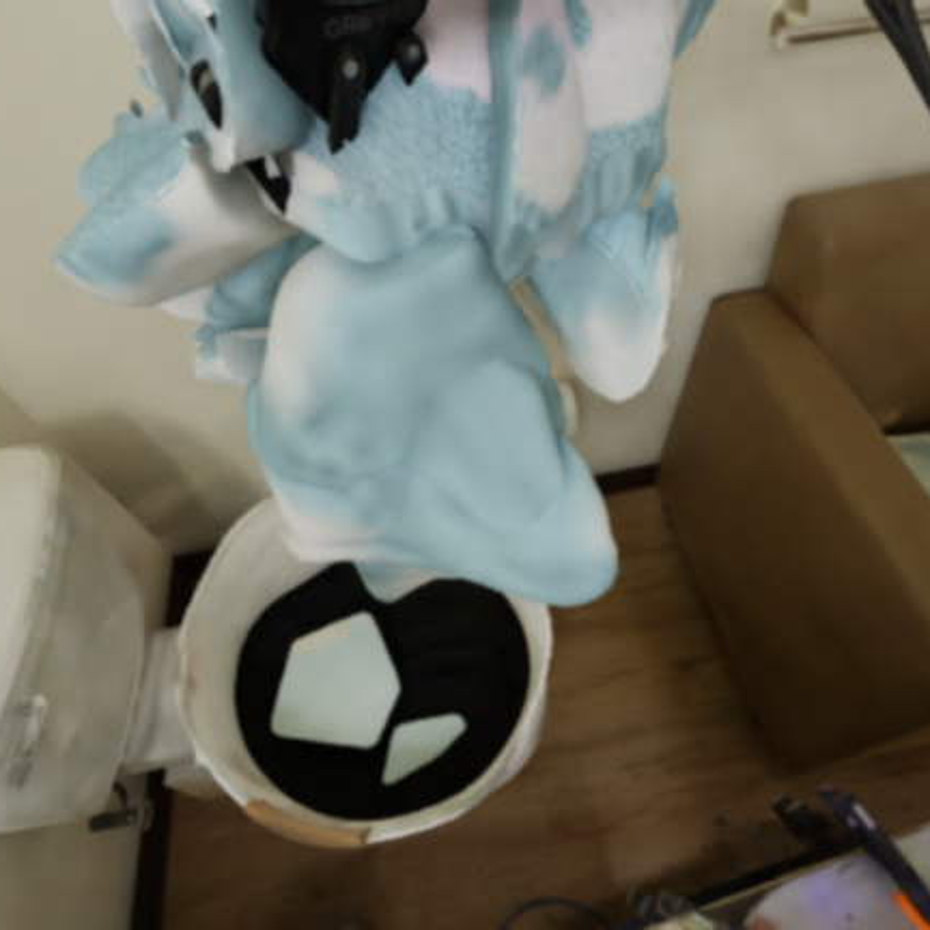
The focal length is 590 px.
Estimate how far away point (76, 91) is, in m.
0.697
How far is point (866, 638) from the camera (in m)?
0.831
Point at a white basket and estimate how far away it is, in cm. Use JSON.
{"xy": [209, 646], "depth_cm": 72.9}
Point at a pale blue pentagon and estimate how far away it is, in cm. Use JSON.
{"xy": [321, 694], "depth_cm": 74.7}
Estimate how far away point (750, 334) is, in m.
1.006
